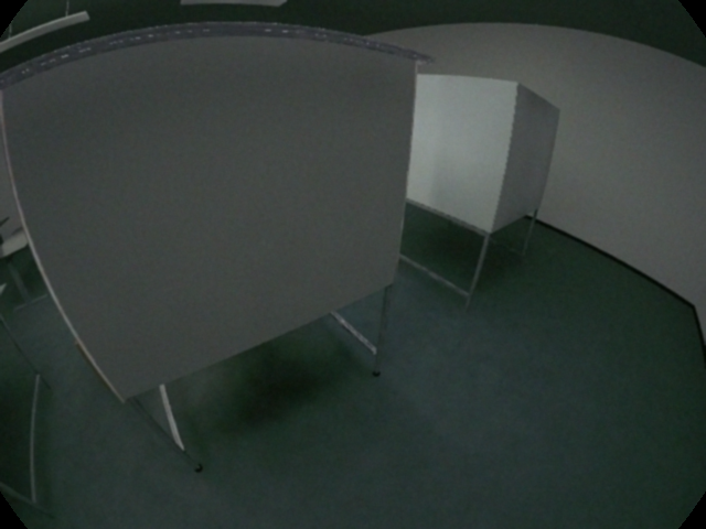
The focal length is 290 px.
Input: Find how much deeper the spot at pixel <414, 338> is than the spot at pixel <316, 456> in this image. (in meters) Answer in a sentence.
Output: Taking the spot at pixel <316, 456> as the reference, the spot at pixel <414, 338> is farther away by 0.76 m.
Input: Find how much deeper the spot at pixel <375, 382> is than the spot at pixel <167, 513> in this image. (in meters) Answer in a sentence.
Output: Taking the spot at pixel <167, 513> as the reference, the spot at pixel <375, 382> is farther away by 0.85 m.
Input: Find the distance between the spot at pixel <185, 319> and the camera. (in meters) Answer in a sentence.
Output: Looking through the camera, the spot at pixel <185, 319> is about 0.74 m away.
